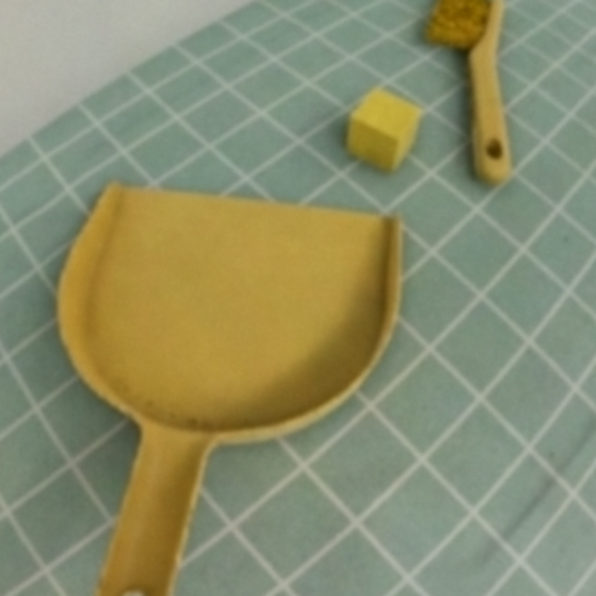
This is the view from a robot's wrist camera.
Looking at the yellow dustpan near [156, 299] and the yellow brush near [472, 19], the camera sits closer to the yellow dustpan.
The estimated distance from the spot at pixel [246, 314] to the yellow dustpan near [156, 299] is 5.2 cm.
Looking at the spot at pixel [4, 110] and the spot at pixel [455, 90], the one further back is the spot at pixel [455, 90].
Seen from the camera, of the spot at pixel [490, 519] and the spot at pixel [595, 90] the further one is the spot at pixel [595, 90].
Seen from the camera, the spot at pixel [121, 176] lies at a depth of 33.4 cm.
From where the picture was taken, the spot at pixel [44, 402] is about 26.7 cm away.
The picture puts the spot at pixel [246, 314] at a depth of 28.7 cm.
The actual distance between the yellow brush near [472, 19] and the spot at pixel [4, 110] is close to 38.3 cm.
